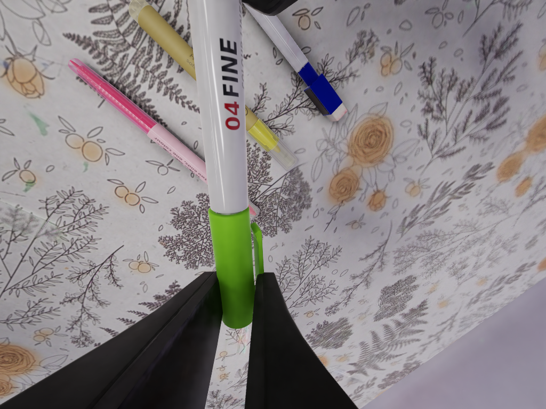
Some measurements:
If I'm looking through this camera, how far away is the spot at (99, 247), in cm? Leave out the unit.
14.8
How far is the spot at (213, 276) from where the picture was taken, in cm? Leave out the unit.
6.0
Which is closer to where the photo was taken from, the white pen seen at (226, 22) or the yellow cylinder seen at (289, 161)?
white pen
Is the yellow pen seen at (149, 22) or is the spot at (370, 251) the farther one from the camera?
spot at (370, 251)
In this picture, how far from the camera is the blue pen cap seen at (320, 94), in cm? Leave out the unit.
12.3
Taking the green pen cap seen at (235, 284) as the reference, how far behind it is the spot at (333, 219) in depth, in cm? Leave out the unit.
12.1
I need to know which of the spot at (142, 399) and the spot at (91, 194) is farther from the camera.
spot at (91, 194)
